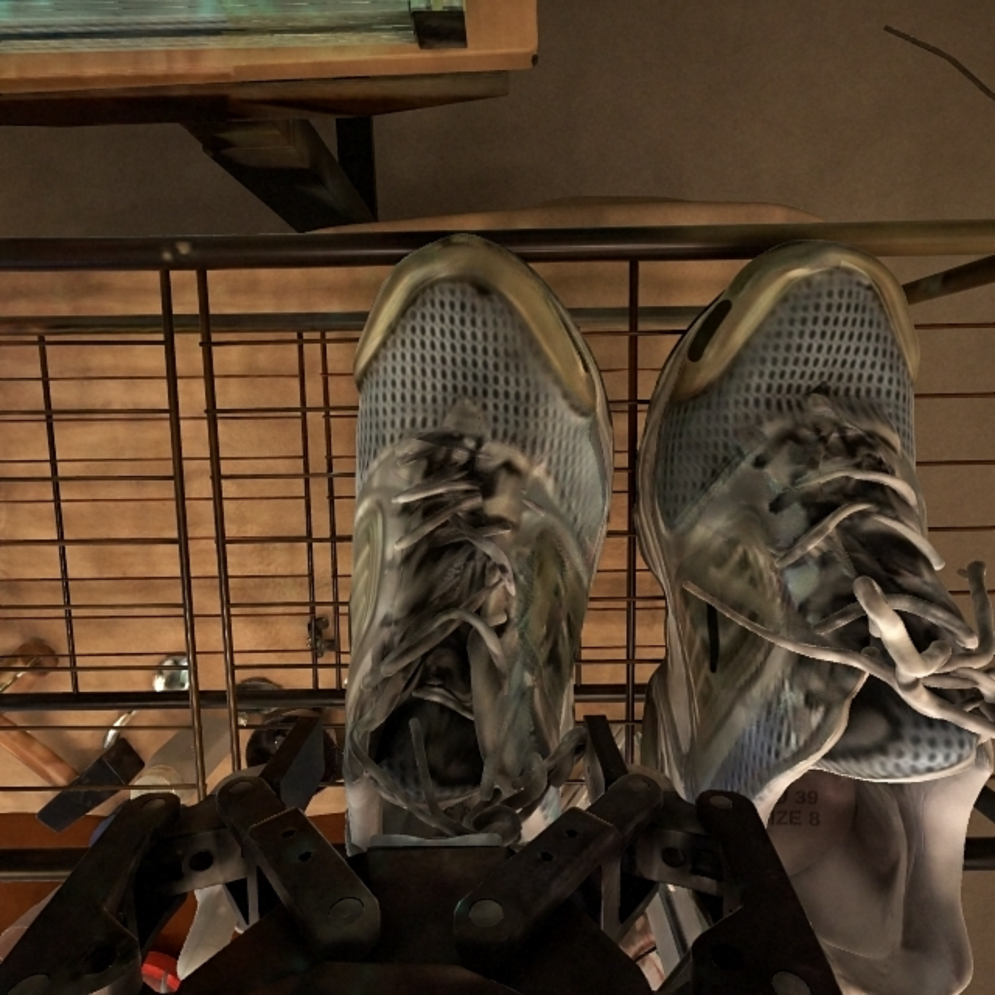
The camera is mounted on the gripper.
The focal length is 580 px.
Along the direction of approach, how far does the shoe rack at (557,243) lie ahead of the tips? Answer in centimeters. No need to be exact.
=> About 6 cm.
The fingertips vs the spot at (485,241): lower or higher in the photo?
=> In the photo, the fingertips appear lower than the spot at (485,241).
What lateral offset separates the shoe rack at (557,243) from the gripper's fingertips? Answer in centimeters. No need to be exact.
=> Best guess: 4 cm to the right.
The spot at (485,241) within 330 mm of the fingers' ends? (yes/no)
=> yes
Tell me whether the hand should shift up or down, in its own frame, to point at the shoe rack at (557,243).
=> Move up.
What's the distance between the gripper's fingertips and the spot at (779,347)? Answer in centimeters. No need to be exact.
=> Roughly 18 cm.
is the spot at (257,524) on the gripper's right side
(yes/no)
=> no
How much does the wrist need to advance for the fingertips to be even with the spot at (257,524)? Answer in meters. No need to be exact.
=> Looks like 0.38 m.
